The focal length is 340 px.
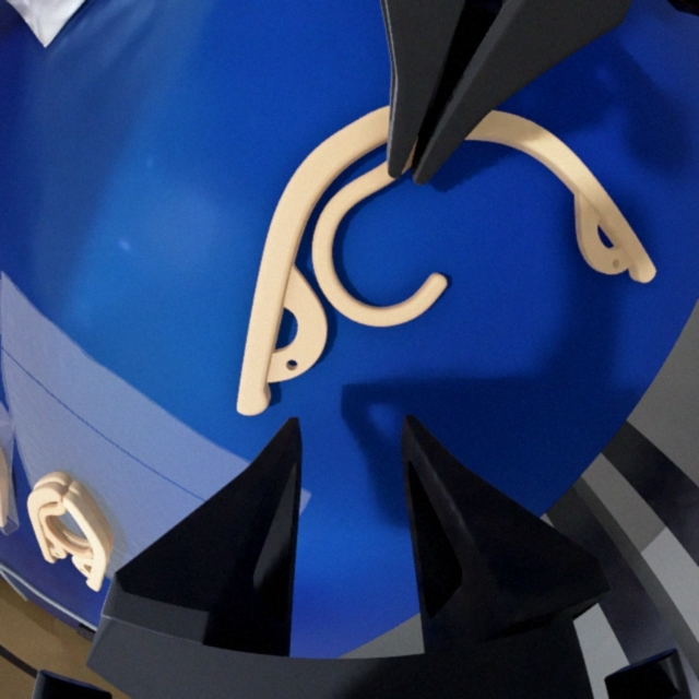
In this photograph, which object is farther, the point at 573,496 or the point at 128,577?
the point at 573,496

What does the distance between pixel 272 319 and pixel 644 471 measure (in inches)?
14.03

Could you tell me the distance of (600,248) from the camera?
113 millimetres

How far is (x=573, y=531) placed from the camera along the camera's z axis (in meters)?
0.270

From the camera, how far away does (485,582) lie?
0.042 m

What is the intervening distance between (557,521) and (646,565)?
0.402ft

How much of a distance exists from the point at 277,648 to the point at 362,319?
0.105 m

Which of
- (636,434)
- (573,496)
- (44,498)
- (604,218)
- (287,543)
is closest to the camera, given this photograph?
(287,543)

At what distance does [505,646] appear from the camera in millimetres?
29

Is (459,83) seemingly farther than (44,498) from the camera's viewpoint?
No

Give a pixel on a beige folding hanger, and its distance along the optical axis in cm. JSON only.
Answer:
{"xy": [64, 481], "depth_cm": 14.5}

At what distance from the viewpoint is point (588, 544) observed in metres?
0.246

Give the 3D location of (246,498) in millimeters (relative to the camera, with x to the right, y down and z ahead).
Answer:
(-21, 30, 62)

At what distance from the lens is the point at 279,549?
8.4 cm

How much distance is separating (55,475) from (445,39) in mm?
261

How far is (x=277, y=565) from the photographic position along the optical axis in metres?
0.081

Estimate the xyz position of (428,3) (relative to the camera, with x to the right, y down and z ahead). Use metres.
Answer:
(0.015, -0.063, 0.039)

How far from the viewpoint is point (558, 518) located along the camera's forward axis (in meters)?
0.298
